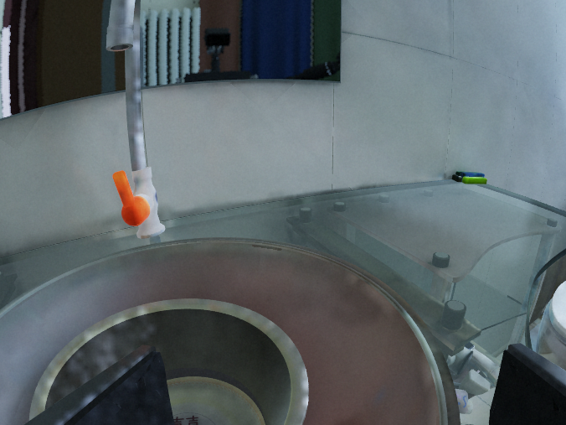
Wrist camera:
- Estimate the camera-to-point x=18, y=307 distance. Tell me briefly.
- The camera sees point x=18, y=307 at a depth of 0.259 m.
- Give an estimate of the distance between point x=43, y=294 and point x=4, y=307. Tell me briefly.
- The actual distance between point x=43, y=294 and point x=4, y=307 is close to 0.050 m.
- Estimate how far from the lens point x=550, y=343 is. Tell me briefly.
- The range from the camera to point x=550, y=343 is 0.684 m.
